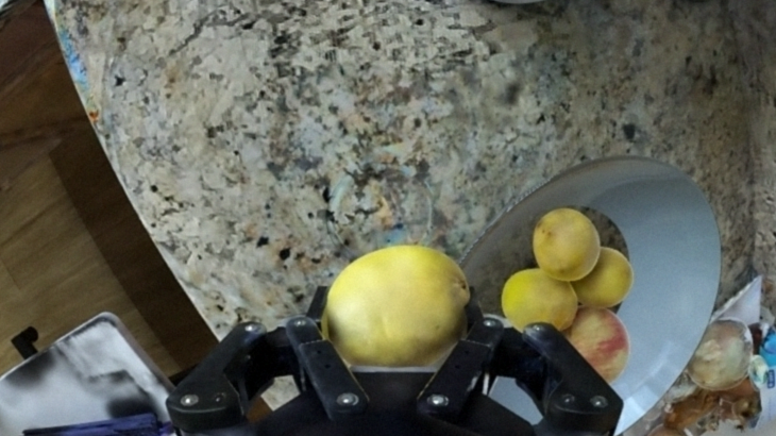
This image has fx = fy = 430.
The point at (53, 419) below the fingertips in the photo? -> yes
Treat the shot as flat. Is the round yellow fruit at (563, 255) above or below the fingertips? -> above
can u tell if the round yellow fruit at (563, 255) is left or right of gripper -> right
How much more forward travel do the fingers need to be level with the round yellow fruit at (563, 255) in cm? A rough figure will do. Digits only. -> 10
